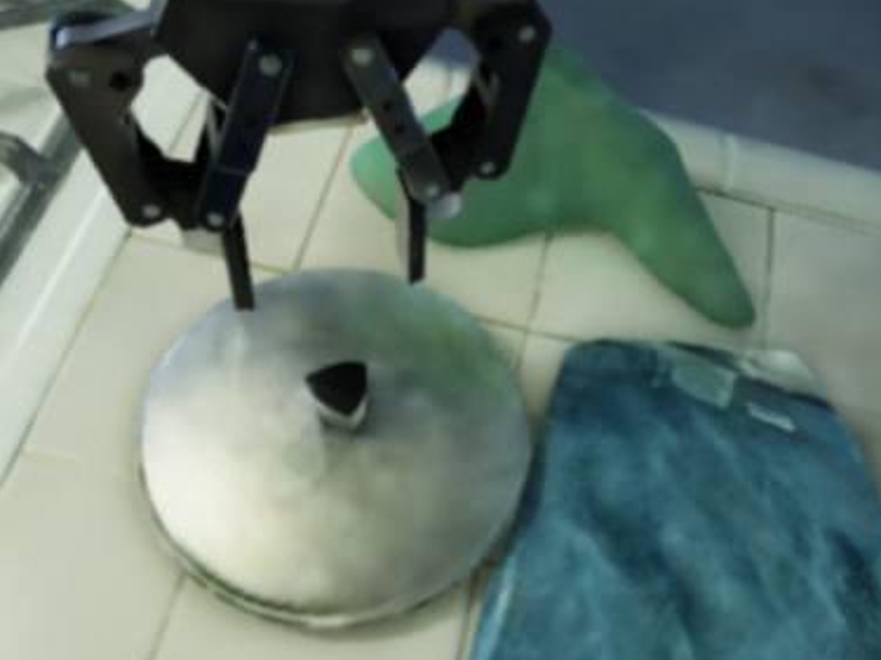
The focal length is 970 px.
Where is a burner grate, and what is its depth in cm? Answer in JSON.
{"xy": [48, 174], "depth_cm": 46.2}
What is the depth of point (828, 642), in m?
0.37
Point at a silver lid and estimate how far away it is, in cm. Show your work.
Pixel: (351, 515)
Endpoints: (197, 583), (467, 313)
Size in pixels = √((467 − 197)² + (583 − 313)²) = 382 px
Real size ≈ 15.5 cm
Distance = focal length × real size / size in pixels = 970 × 15.5 / 382 = 39.4 cm
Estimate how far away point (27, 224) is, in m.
0.45
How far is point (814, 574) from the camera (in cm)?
38.4
